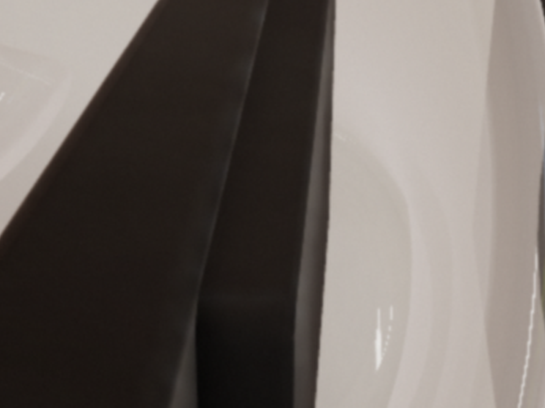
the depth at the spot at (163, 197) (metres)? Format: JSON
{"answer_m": 0.039}
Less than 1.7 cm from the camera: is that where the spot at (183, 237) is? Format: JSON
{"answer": false}
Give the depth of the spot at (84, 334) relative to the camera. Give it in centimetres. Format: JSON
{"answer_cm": 3.2}
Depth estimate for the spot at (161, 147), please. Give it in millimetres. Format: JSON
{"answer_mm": 42}
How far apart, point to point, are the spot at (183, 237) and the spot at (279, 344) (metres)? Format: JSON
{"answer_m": 0.005}
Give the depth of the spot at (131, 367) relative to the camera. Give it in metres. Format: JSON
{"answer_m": 0.031}
